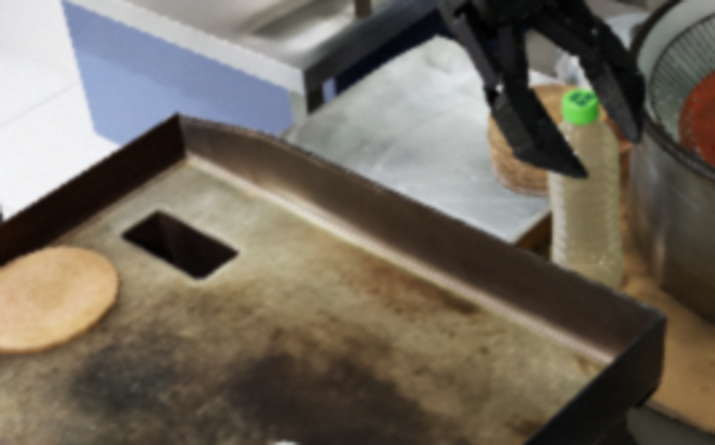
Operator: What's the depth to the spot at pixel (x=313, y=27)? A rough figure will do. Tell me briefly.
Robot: I'd say 1.8 m.
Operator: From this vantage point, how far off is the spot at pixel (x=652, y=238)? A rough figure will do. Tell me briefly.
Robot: 1.3 m from the camera.
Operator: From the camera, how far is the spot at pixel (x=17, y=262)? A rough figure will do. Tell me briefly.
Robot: About 1.2 m.
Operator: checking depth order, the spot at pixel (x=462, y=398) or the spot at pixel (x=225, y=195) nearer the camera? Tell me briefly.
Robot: The spot at pixel (x=462, y=398) is the nearer one.
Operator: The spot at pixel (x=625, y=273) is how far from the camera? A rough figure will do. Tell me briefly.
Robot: Roughly 1.4 m from the viewpoint.
